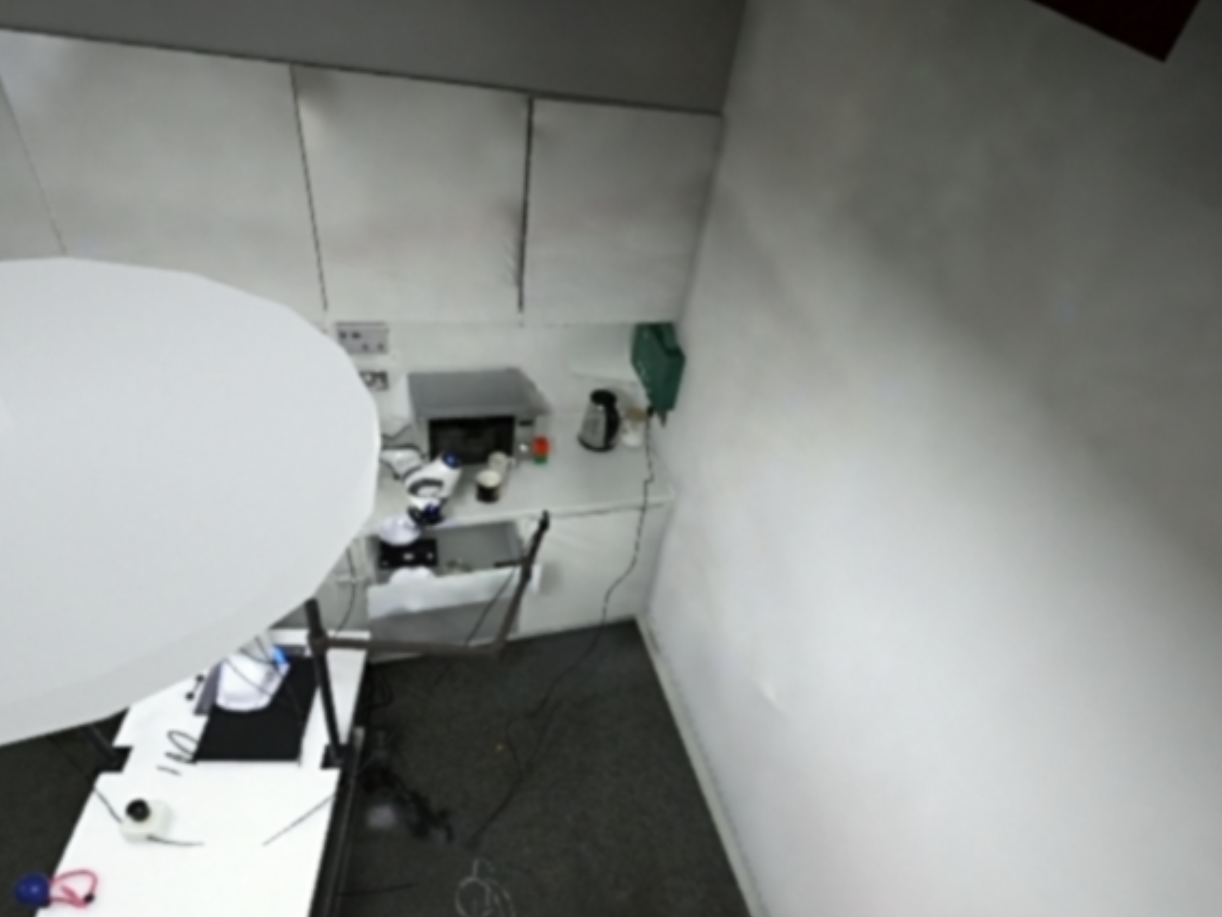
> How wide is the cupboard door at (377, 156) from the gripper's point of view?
My estimate is 0.59 meters.
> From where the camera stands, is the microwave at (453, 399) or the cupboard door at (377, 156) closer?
The cupboard door is nearer the lens.
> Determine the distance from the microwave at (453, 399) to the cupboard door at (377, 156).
About 0.92 meters, straight-line.
